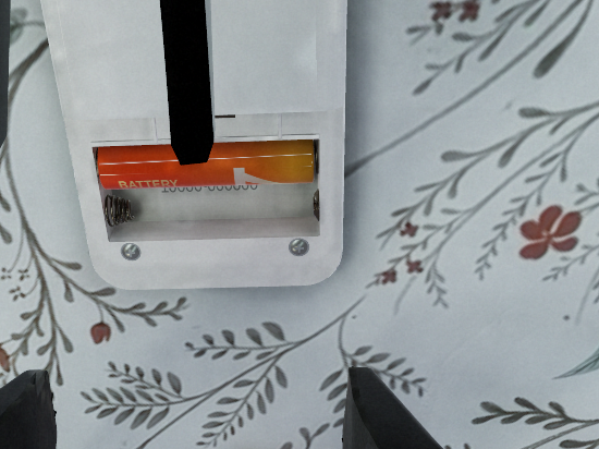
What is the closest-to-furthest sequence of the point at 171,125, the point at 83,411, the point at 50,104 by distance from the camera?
the point at 171,125, the point at 50,104, the point at 83,411

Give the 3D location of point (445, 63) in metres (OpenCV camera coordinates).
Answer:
(0.029, -0.032, 0.151)

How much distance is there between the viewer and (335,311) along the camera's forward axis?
17.9 centimetres

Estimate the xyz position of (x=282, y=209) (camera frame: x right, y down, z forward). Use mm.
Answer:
(-4, -3, 160)

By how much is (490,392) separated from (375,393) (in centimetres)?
10.2

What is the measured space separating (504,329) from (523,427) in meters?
0.035

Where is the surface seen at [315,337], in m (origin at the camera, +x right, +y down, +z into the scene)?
(0.004, 0.029, 0.182)

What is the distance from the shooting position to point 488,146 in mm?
160

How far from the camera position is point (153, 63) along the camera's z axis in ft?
0.434

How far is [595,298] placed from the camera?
0.179 meters

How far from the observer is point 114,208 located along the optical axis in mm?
156

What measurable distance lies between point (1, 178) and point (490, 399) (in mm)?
135

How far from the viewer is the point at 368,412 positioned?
0.309 ft

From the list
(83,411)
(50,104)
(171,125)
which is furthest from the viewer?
(83,411)

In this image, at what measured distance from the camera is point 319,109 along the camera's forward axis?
0.137m

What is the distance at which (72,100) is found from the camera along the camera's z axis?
0.135 meters

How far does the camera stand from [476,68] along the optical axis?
15.2 centimetres

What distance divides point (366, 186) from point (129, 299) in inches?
2.52

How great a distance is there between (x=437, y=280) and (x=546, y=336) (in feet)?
0.110

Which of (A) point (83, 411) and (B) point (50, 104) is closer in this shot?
(B) point (50, 104)

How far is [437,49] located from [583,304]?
2.95 inches
